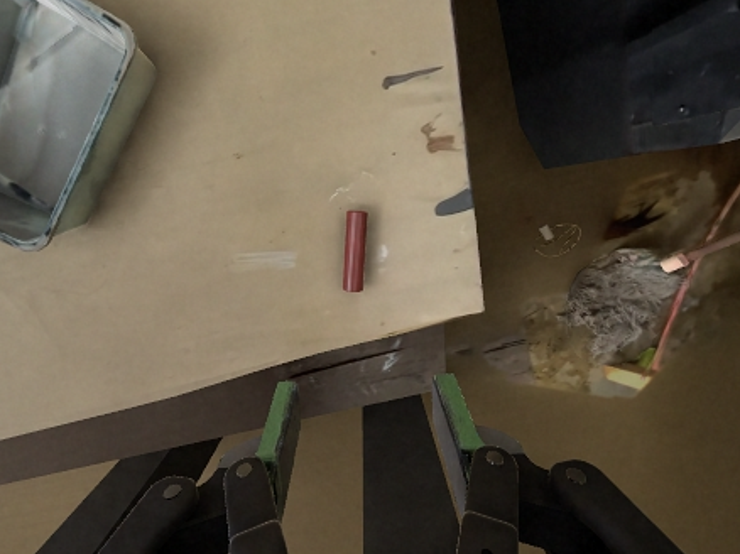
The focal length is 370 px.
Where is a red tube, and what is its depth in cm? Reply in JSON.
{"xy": [355, 250], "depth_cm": 29.7}
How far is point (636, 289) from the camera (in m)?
0.971
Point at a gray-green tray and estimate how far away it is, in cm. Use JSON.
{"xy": [24, 46], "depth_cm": 29.3}
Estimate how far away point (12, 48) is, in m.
0.294
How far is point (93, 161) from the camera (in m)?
0.278
